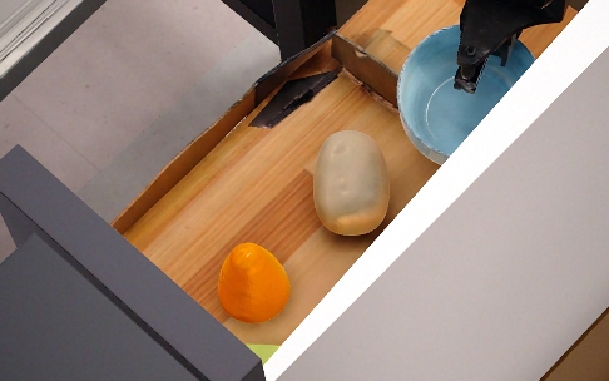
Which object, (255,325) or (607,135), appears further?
(255,325)

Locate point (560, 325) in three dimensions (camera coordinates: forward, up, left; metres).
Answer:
(0.794, -0.056, -0.106)

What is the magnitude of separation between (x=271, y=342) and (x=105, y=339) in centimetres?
56.3

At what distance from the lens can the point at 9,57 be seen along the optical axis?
3.473 feet

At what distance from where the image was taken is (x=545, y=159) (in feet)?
2.041

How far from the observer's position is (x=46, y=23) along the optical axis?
1.067 m

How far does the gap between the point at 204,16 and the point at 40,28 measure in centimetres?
64.0

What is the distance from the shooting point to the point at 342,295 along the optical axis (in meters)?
0.564

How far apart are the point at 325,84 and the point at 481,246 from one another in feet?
1.422

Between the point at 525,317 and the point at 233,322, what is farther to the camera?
the point at 233,322

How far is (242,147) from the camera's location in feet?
3.413

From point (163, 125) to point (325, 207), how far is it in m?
0.682

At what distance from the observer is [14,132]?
166.0 cm

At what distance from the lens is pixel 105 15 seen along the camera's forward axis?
1706 mm

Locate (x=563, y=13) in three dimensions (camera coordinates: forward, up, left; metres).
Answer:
(0.890, 0.082, -0.120)

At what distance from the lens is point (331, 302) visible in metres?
0.563

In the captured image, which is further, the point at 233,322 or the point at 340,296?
the point at 233,322
